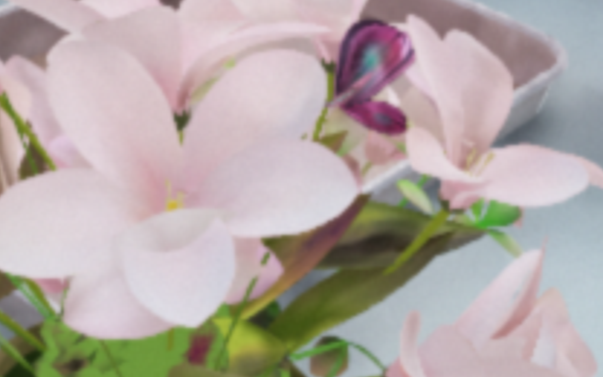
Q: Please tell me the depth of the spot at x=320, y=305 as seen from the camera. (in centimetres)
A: Depth: 32.9 centimetres.
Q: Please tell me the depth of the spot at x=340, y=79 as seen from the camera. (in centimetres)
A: Depth: 30.6 centimetres.
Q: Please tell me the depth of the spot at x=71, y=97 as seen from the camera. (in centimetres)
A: Depth: 25.3 centimetres.
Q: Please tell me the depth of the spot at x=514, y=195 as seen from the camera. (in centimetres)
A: Depth: 29.0 centimetres.
